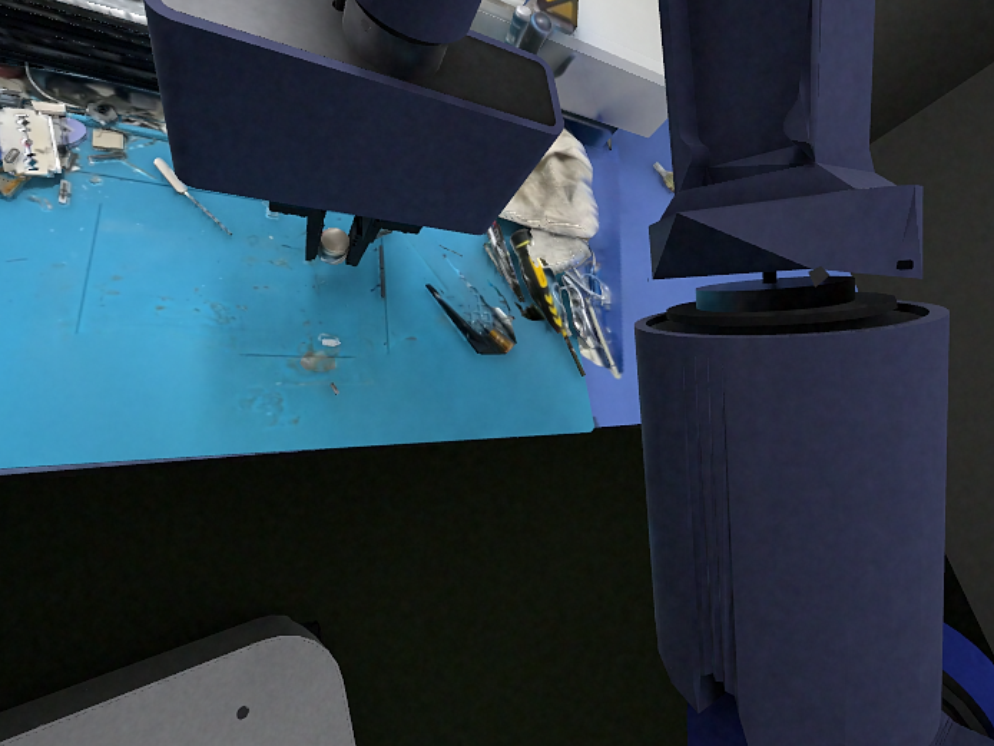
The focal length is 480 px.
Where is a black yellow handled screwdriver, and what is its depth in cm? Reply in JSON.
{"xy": [543, 288], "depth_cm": 38.4}
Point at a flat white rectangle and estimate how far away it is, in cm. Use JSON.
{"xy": [42, 123], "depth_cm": 27.2}
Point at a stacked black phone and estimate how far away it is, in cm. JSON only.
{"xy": [20, 33], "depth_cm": 26.8}
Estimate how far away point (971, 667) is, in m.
0.187
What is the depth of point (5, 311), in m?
0.243
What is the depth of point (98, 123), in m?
0.293
